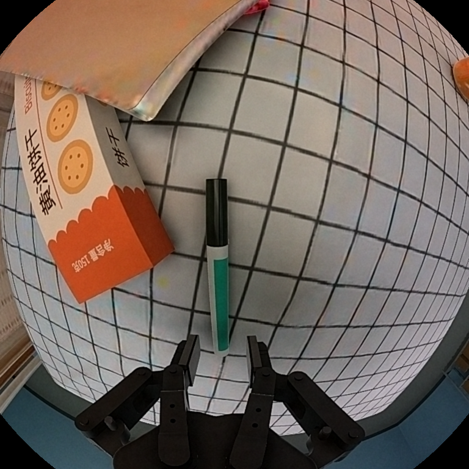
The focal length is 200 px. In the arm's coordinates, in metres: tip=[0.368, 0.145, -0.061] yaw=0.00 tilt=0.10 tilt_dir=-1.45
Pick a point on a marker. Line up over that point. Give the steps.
Marker: at (215, 256)
Spot straight below the gripper: (223, 336)
Error right in the picture ≈ -0.003 m
Error up in the picture ≈ 0.071 m
Picture right, in the arm's axes = (cos(yaw), sin(yaw)) = (cos(0.00), sin(0.00)) = (1.000, 0.000)
Picture up, in the arm's axes = (-sin(yaw), cos(yaw)) = (0.000, 1.000)
Move = error right × picture right + error up × picture up = -0.003 × (1.000, 0.000) + 0.071 × (0.000, 1.000) = (-0.003, 0.071) m
New position = tip + move = (0.368, 0.145) + (-0.003, 0.071) = (0.365, 0.216) m
Distance to move = √((-0.003)² + 0.071²) = 0.071 m
Lined up before the move (within 0.02 m)? 0.071 ≥ 0.02, so no
